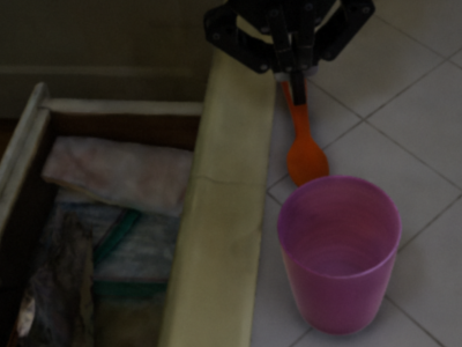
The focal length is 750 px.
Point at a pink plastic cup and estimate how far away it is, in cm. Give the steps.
Pixel: (335, 249)
Edges: (314, 328), (352, 176)
Size in the image = sqrt((352 - 314)**2 + (328 - 176)**2) = 157 px
Actual size ~ 10.0 cm
Depth = focal length * actual size / size in the image = 750 * 10.0 / 157 = 47.8 cm
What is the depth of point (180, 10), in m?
1.652
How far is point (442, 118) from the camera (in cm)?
63.6
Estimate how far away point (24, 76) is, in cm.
178.7
